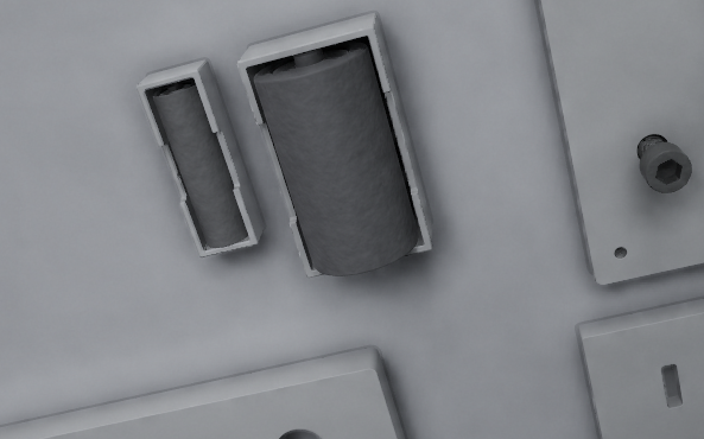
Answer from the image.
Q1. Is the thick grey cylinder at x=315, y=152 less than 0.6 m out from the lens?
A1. yep

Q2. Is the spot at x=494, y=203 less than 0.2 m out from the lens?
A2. nope

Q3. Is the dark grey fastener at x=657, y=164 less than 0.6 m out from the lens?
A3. yep

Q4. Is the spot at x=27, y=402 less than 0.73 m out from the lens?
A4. yep

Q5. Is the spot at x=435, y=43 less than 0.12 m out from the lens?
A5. nope

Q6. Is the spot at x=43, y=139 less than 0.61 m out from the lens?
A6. yep

